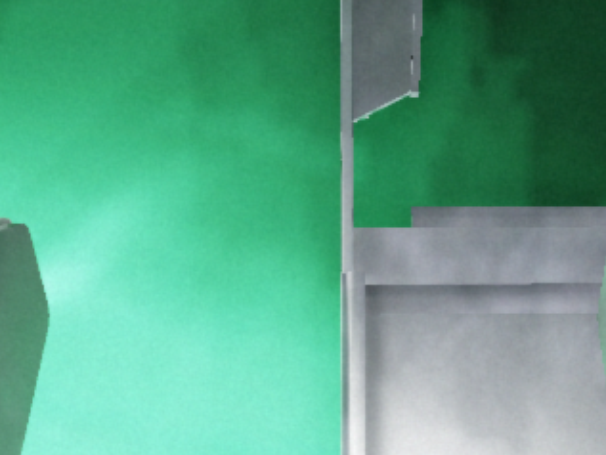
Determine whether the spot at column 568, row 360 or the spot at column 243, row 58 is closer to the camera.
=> the spot at column 568, row 360
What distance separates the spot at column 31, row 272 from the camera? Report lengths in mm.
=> 109 mm
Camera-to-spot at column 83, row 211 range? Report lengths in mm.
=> 189 mm
